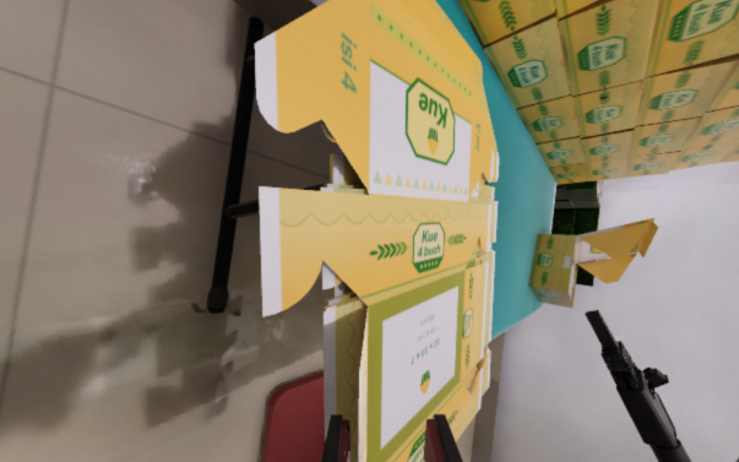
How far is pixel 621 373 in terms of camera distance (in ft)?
1.629

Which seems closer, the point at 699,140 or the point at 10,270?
the point at 10,270

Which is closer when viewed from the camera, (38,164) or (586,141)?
(38,164)

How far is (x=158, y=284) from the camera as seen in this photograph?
0.356 m

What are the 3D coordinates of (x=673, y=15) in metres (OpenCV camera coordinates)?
(0.274, -0.194, 0.229)

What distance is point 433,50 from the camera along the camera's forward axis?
0.608 ft

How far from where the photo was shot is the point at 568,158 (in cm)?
53.6

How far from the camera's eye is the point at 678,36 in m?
0.247

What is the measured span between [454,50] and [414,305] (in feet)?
0.688

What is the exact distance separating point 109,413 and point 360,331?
1.400ft

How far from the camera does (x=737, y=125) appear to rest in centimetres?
38.4

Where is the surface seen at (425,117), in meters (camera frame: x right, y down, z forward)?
(0.042, -0.084, 0.184)

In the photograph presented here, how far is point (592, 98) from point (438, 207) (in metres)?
0.331

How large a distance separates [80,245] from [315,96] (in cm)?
38.6

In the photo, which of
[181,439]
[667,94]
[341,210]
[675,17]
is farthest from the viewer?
[181,439]

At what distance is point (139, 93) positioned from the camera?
0.330 metres

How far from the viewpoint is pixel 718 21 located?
0.752ft
